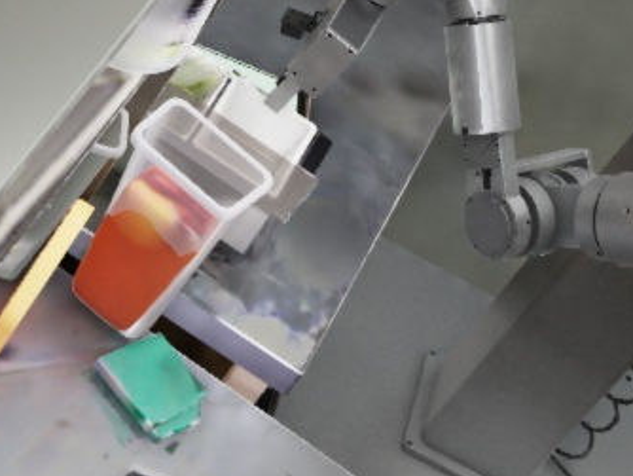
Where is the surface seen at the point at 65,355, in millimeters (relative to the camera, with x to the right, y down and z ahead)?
(-256, 120, 3005)

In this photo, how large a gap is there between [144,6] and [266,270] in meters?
1.203

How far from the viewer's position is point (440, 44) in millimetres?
3551

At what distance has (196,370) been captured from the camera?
3079 mm

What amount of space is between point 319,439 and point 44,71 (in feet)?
6.009

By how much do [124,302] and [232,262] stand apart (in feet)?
0.547

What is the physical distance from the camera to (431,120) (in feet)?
11.325

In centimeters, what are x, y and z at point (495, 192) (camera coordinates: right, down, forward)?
(18.5, -4.7, 305.0)

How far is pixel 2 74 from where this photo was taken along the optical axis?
1867 millimetres

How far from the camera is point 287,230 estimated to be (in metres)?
3.215

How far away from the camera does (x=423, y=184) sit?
4734mm

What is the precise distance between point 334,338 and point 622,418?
17.24 inches

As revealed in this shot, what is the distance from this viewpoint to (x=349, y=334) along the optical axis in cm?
381.9

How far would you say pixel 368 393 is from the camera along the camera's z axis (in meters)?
3.768
